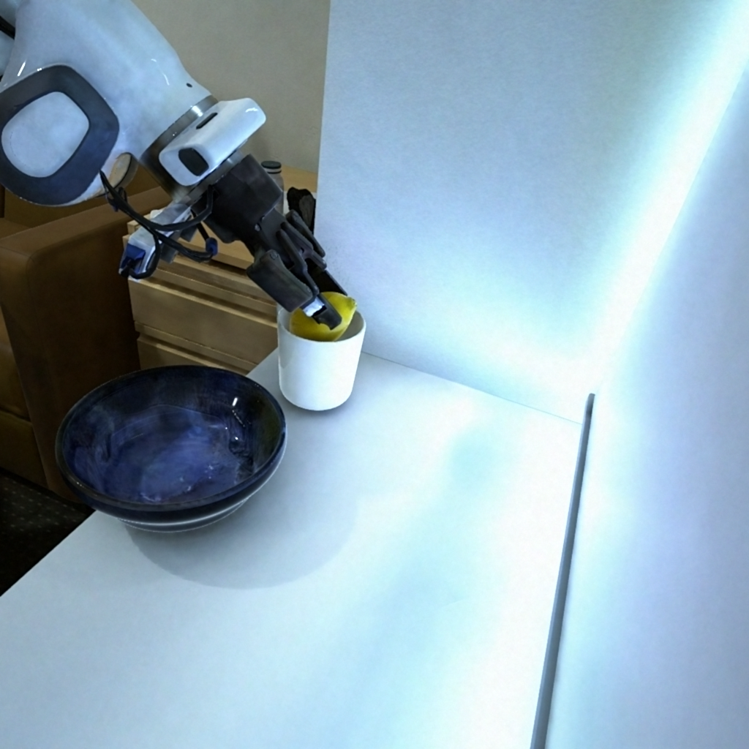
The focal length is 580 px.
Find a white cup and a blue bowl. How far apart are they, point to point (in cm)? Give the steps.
White cup: at (317, 375), depth ≈ 59.1 cm
Blue bowl: at (132, 425), depth ≈ 54.3 cm
Offset across the image ≈ 17.4 cm
Depth offset = 59.1 − 54.3 = 4.8 cm
Distance = √(offset across the image² + depth offset²) = √(17.4² + 4.8²) = 18.0 cm
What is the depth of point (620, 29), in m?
0.482
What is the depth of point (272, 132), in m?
1.673
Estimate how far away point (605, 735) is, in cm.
24.0
